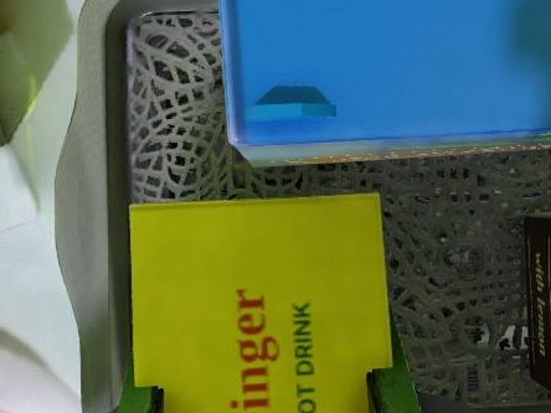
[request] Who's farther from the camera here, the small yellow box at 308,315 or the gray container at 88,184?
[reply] The gray container.
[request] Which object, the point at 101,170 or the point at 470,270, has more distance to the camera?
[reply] The point at 470,270.
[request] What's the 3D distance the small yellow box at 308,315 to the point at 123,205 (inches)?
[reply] 5 inches.
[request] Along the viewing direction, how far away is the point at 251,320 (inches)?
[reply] 5 inches.
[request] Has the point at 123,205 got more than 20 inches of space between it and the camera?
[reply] Nope.
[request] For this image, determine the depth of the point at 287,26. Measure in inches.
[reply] 2 inches.
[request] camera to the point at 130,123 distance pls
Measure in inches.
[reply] 10 inches.
